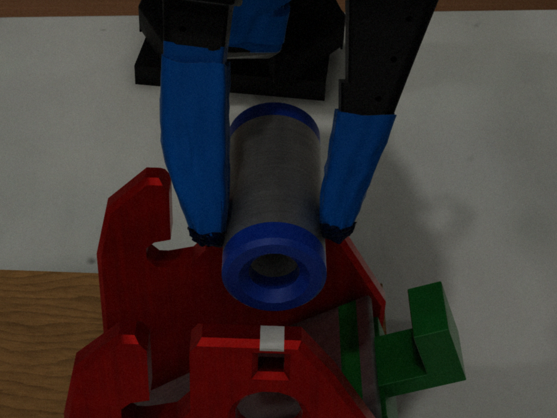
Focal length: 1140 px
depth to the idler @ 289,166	29 centimetres.
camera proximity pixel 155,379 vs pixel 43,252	Pixel 155,379.
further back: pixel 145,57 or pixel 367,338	Pixel 145,57.
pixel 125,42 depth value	63 centimetres.
